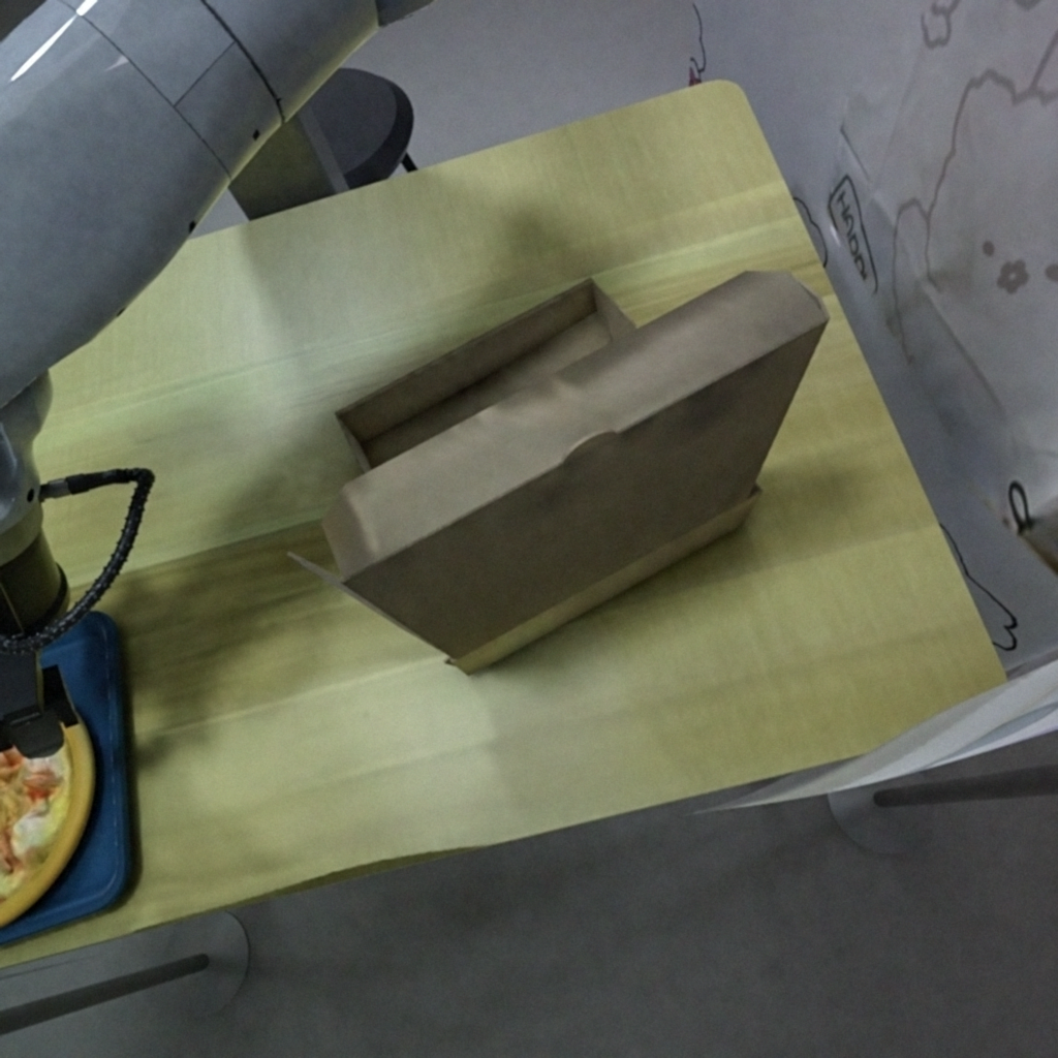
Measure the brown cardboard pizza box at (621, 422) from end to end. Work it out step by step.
Physical size ≈ 22.1 cm
Endpoints: (330, 583), (826, 310)
Apparent size = √((826 − 330)² + (583 − 310)²) = 566 px
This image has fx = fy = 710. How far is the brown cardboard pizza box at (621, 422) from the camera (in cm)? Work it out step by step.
Depth = focal length × physical size / apparent size = 710 × 22.1 / 566 = 27.7 cm
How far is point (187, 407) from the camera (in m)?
0.633
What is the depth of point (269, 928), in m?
1.148
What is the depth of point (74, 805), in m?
0.487
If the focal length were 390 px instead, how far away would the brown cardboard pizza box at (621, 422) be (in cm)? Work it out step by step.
Depth = focal length × physical size / apparent size = 390 × 22.1 / 566 = 15.2 cm
